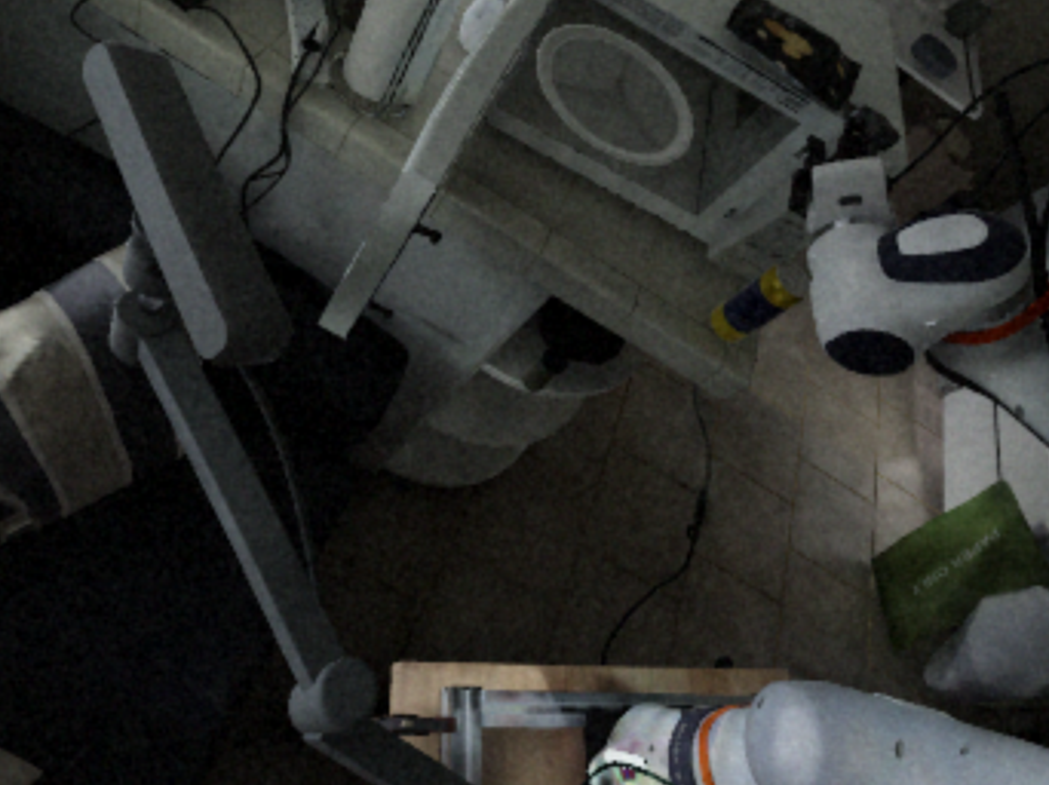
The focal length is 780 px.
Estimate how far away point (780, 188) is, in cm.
109.1
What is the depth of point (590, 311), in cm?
112.8
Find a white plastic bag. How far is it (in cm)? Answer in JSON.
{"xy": [986, 663], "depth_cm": 194.1}
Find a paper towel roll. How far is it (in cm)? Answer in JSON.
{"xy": [394, 44], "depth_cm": 99.5}
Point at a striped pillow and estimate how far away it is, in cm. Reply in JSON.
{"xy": [1, 446], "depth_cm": 87.6}
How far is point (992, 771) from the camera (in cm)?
55.9
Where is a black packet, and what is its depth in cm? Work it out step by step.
Location: (789, 47)
Endpoints: (733, 12), (855, 88)
Apparent size = sqrt((855 - 733)^2 + (88 - 12)^2) = 144 px
Physical size: about 18.0 cm
Depth = focal length * physical size / apparent size = 780 * 18.0 / 144 = 97.5 cm
